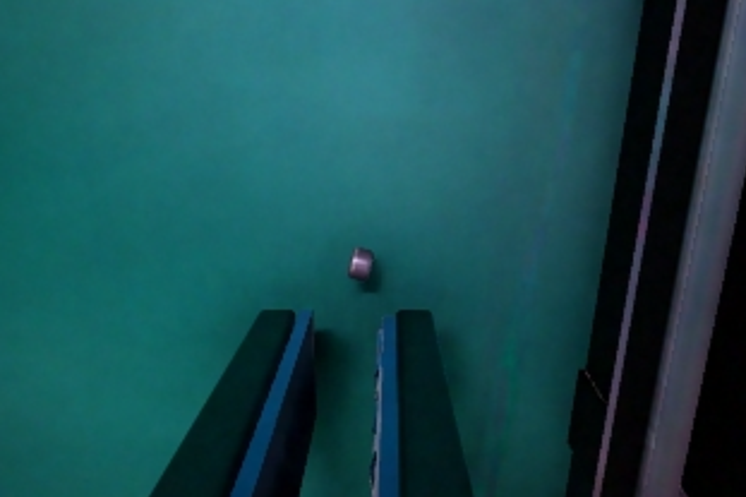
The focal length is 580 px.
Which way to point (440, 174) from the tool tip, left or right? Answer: Confirmed: right.
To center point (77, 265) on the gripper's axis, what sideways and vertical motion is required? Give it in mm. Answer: Move the gripper 49 millimetres to the left and 14 millimetres up.
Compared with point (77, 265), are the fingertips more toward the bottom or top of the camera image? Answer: The fingertips are nearer the bottom of the camera image than point (77, 265).
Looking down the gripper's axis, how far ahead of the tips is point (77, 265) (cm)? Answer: Point (77, 265) is 1.0 centimetres ahead.
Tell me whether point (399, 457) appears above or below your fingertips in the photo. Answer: Point (399, 457) appears below the fingertips in the photo.
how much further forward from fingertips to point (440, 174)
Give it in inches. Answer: Roughly 0.4 inches.
